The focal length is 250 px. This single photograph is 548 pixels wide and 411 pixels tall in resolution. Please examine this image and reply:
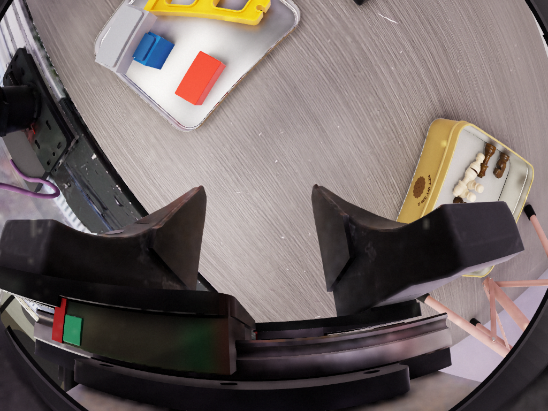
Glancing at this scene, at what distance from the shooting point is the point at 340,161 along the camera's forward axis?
10.70 inches

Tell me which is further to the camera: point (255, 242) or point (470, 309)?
point (470, 309)

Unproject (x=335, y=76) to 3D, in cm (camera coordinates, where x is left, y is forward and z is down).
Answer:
(-6.5, 23.6, -13.6)

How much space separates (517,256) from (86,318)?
621 mm

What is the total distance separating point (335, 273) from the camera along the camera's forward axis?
4.30 inches

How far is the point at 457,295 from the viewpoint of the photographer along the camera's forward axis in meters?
0.362

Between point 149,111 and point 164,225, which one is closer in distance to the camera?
point 164,225

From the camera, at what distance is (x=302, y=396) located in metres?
0.024

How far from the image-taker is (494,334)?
219mm

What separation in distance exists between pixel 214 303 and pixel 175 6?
286 millimetres

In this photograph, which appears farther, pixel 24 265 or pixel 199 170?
pixel 199 170

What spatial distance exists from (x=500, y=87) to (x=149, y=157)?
485mm

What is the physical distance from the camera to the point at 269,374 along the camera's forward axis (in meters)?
0.030

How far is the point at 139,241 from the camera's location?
7.3 cm

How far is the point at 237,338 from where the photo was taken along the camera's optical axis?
0.116 ft

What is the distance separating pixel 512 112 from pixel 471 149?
0.386 feet

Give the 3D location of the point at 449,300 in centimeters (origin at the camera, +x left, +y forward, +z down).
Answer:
(-33.0, 36.6, 17.8)
